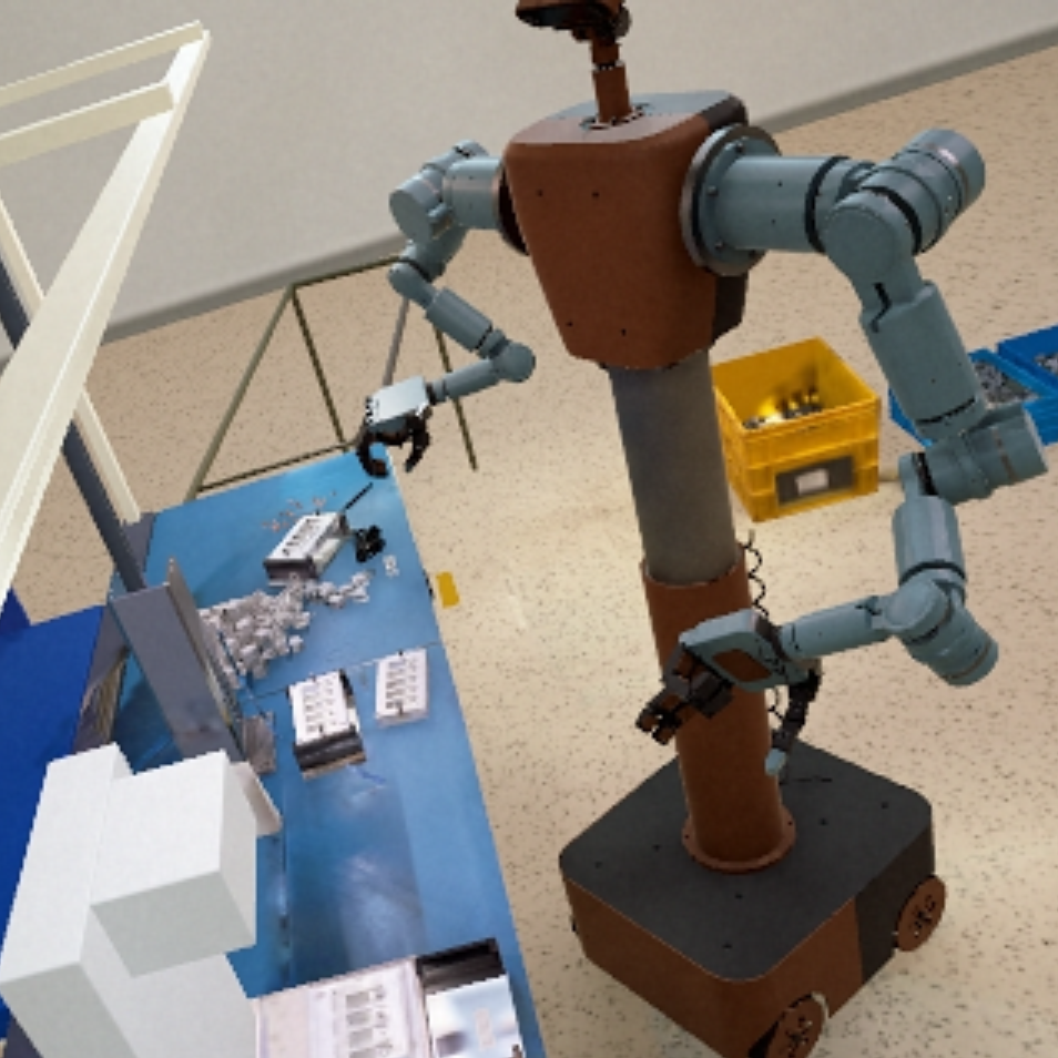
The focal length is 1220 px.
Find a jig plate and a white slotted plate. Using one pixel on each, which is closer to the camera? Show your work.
Jig plate: pixel (384, 1029), depth ≈ 124.3 cm
White slotted plate: pixel (400, 700), depth ≈ 179.4 cm
Comparison: 124.3 < 179.4
Closer to the camera: jig plate
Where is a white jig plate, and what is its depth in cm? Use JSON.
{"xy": [311, 706], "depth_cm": 178.7}
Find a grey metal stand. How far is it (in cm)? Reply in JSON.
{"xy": [204, 710], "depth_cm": 171.7}
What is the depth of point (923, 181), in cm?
121.1
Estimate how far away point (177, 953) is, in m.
1.01
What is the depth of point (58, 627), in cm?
231.6
